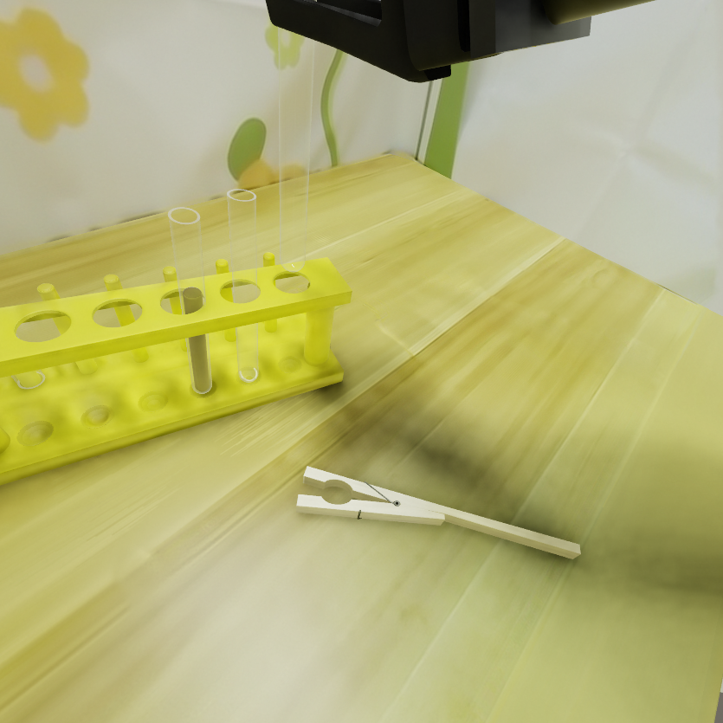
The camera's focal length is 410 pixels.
> Which lies at a shorter distance from the camera: the yellow test tube rack seen at 71,409 or the empty glass test tube seen at 238,203?
The empty glass test tube.
> Pick the nearer of pixel 590,280 and the wooden test tube holder seen at 429,514.
The wooden test tube holder seen at 429,514.
> Find the distance between pixel 11,276 and the camera. A rough figure will do.
36 cm.
> If I'm looking through this camera, how far away is pixel 136,652? A rough figure will do.
19 cm.
> Given pixel 448,325 and pixel 165,606, return the one farther from the camera.
Pixel 448,325.
> Tell me how far into the scene pixel 281,19 sits, measured from the camera. A rough figure will do.
16 cm.
> what depth is pixel 400,436 at
A rough figure will do.
30 cm.
